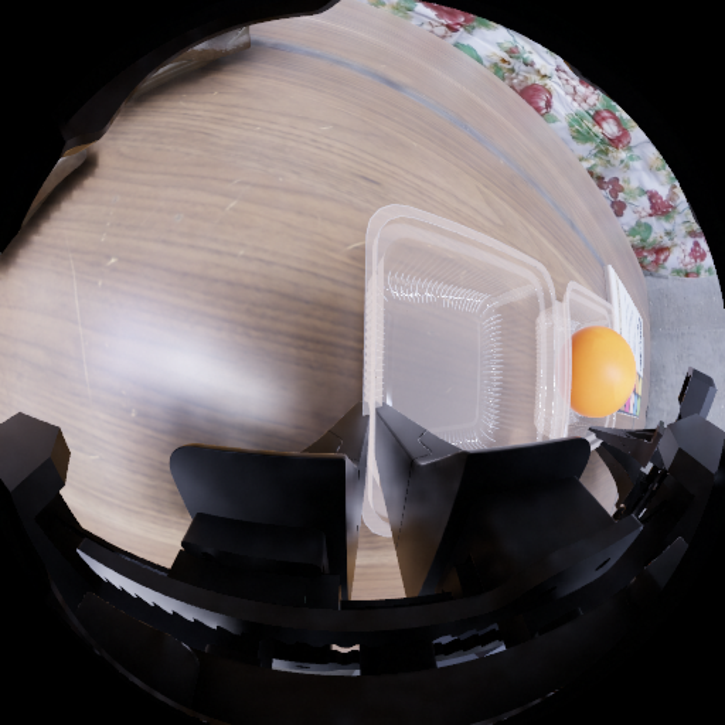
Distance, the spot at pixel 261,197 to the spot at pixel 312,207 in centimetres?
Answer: 2.7cm
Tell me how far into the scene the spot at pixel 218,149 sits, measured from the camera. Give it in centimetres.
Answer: 10.4cm
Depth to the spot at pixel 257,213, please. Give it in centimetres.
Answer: 11.5cm
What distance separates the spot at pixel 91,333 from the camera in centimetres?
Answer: 8.3cm
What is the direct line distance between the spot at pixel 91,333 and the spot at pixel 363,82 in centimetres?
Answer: 25.2cm
